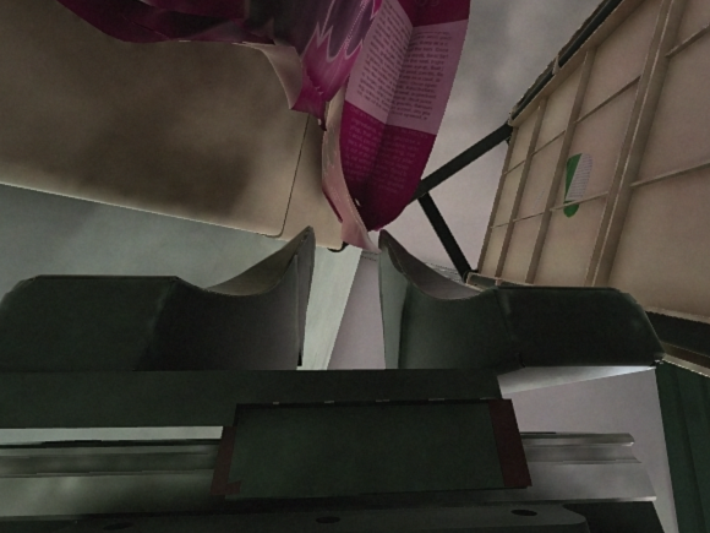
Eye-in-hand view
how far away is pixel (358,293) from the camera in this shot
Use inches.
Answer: 37.8 in
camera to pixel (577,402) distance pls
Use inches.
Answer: 32.2 in
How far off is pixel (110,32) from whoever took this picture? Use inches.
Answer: 1.3 in
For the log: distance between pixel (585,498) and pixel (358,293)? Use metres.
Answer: 0.929 m
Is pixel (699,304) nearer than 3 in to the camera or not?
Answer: nope
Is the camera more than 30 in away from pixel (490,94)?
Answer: nope
